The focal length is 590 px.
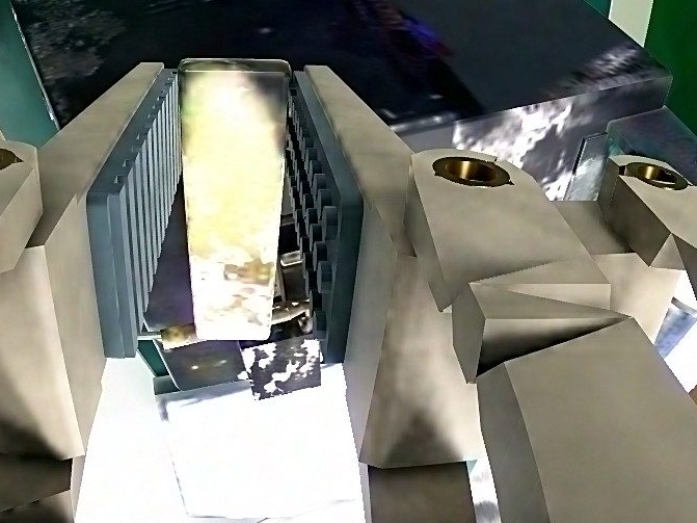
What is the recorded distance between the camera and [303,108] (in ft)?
0.266

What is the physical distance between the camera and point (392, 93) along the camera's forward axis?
170mm

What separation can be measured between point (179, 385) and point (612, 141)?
7.45 inches

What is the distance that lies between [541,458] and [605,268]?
1.13 inches

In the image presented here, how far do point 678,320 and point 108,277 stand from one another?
0.182 m

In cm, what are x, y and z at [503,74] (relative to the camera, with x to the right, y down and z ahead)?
(5.1, -5.8, 17.6)

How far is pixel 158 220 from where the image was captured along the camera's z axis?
0.242 ft

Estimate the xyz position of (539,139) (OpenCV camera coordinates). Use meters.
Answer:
(0.062, -0.037, 0.180)

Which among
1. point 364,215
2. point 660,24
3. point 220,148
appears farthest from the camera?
point 660,24

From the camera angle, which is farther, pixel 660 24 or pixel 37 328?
pixel 660 24

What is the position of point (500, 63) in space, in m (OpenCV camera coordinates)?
(0.051, -0.062, 0.180)

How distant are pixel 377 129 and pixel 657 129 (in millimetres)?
158

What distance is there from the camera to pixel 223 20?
20.1 centimetres

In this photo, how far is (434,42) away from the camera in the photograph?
0.188 meters

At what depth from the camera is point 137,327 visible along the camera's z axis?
6.1cm

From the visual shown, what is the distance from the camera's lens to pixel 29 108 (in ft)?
0.939

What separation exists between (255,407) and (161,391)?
105 millimetres

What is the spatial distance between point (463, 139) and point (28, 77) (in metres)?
0.239

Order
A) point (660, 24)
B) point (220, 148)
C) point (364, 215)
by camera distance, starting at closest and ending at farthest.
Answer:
point (364, 215)
point (220, 148)
point (660, 24)

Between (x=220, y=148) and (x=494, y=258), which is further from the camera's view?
(x=220, y=148)

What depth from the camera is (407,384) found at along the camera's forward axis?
46 millimetres

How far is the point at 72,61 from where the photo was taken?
186 millimetres
